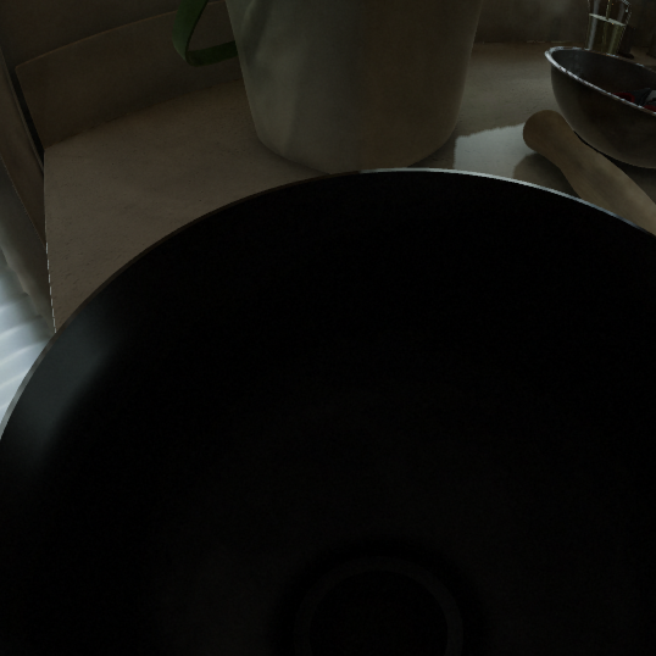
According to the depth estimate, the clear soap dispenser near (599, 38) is 58.0 centimetres from the camera.
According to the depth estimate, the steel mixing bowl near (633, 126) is 30.9 centimetres from the camera.
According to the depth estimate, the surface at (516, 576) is 11.8 centimetres from the camera.
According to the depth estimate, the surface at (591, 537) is 7.0 centimetres from the camera.
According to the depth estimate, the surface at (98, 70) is 42.5 centimetres from the camera.
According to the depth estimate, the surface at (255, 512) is 9.9 centimetres from the camera.
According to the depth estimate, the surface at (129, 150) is 41.1 centimetres from the camera.
